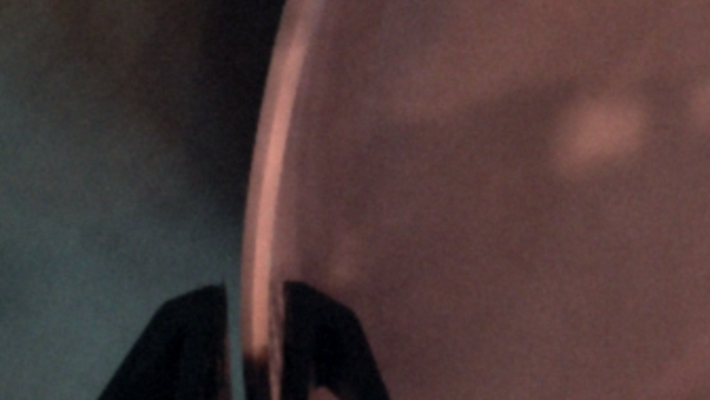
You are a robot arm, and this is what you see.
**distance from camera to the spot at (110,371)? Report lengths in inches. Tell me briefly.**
Measured from the camera, the spot at (110,371) is 8.2 in away.

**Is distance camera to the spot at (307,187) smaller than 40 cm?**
Yep.

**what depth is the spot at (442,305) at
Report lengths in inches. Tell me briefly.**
Along the camera's viewing axis, the spot at (442,305) is 7.1 in out.

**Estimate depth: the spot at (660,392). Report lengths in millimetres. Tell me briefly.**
The camera sees the spot at (660,392) at a depth of 231 mm.

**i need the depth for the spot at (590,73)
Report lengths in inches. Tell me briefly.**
The spot at (590,73) appears at a camera distance of 7.1 in.

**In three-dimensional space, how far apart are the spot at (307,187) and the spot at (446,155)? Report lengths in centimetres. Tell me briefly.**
The straight-line distance between the spot at (307,187) and the spot at (446,155) is 2.5 cm.

